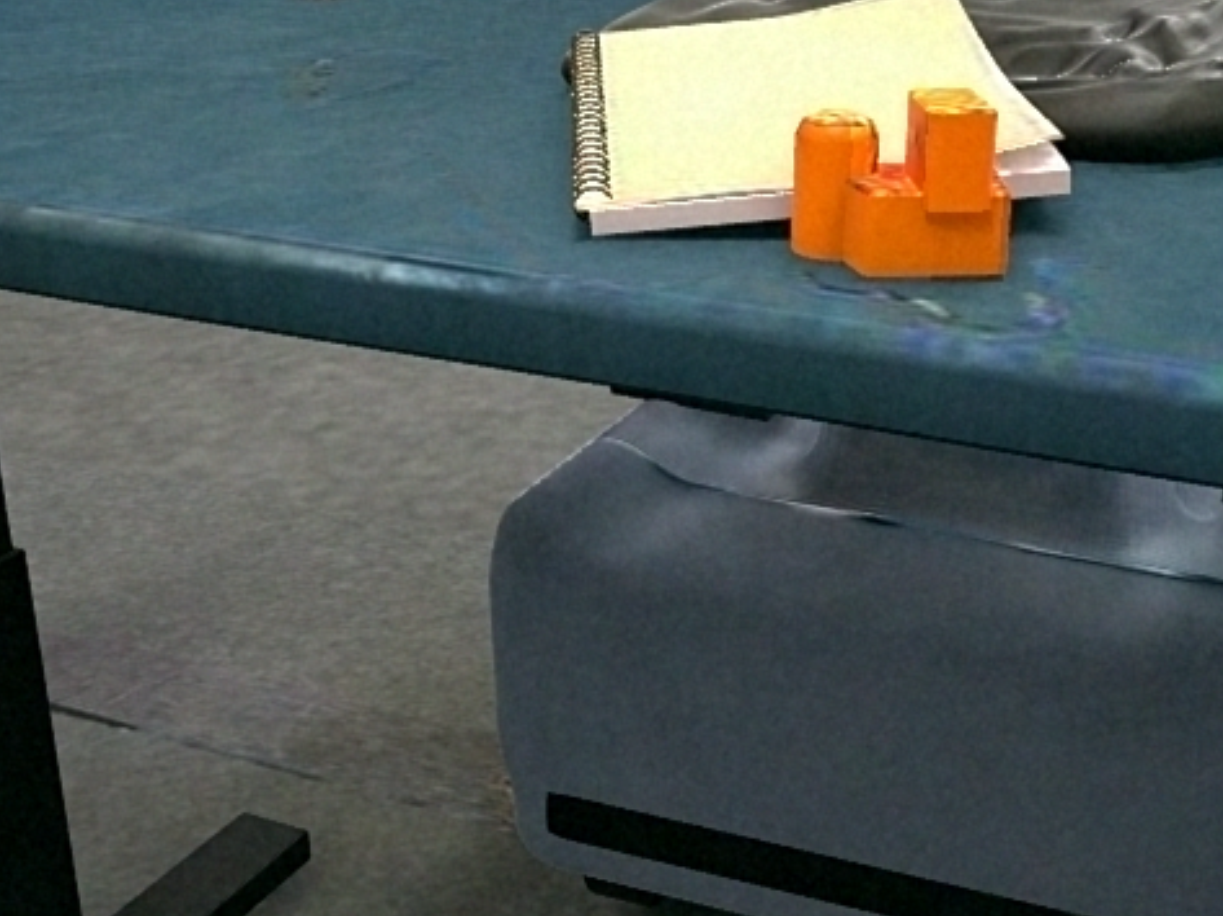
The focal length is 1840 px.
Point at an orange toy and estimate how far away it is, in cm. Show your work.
Position in the image: (950, 143)
Opposite edges: (794, 182), (1002, 182)
Span in the image = 1002 - 794 = 208 px
True span ~ 5.9 cm
Depth = focal length * true span / span in the image = 1840 * 5.9 / 208 = 52.2 cm
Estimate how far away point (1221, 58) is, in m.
0.660
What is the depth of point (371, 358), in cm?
269.9
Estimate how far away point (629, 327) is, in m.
0.494
